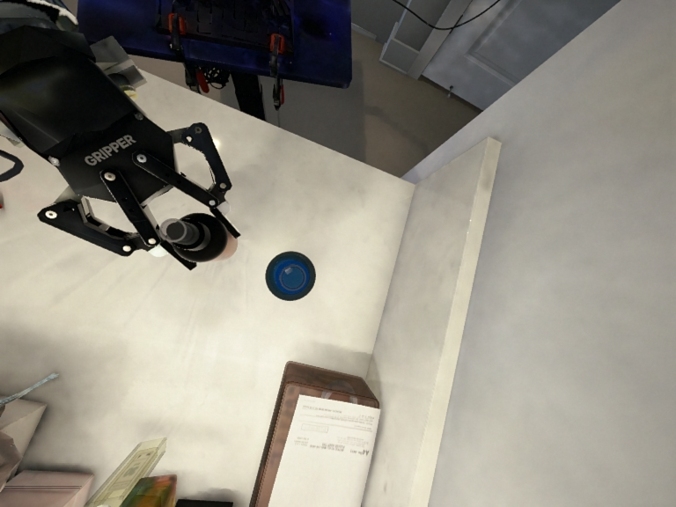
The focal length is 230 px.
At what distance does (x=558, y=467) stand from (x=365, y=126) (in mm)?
1590

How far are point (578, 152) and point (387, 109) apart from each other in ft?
5.071

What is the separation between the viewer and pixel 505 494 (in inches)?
6.41

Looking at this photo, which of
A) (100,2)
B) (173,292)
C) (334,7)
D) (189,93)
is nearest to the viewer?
(173,292)

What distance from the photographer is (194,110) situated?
0.339 meters

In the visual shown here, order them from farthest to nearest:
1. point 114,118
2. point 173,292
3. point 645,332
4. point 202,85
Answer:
point 202,85 > point 173,292 > point 114,118 > point 645,332

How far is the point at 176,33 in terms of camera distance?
1.556 ft

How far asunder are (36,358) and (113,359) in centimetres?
8.0

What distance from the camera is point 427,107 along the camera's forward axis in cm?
154.3

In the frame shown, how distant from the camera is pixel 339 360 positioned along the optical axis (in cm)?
36.1

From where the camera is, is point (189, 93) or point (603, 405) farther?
point (189, 93)

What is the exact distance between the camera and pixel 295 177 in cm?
36.6

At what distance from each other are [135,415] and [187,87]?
152.1 cm

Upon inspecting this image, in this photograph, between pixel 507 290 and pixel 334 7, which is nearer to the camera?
pixel 507 290

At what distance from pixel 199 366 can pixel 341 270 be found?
0.243 meters

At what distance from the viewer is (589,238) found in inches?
6.39

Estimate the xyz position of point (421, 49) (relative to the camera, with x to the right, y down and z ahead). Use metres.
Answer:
(0.494, -1.210, 1.353)

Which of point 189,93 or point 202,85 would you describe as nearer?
point 189,93

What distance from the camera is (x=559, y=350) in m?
0.159

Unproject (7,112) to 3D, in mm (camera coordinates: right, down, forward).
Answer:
(-195, -83, 134)

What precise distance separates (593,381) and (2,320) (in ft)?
1.884

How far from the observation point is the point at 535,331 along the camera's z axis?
0.579 feet

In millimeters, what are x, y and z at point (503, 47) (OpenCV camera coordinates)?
(888, -1106, 1225)
